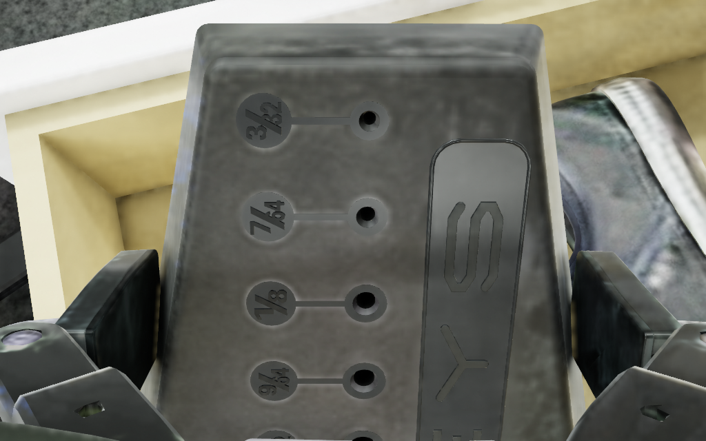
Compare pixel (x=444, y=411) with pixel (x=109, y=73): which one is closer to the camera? That's pixel (x=444, y=411).
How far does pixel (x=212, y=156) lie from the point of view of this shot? Its depth is about 11.5 cm.
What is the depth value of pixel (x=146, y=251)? I'd say 14.0 cm.
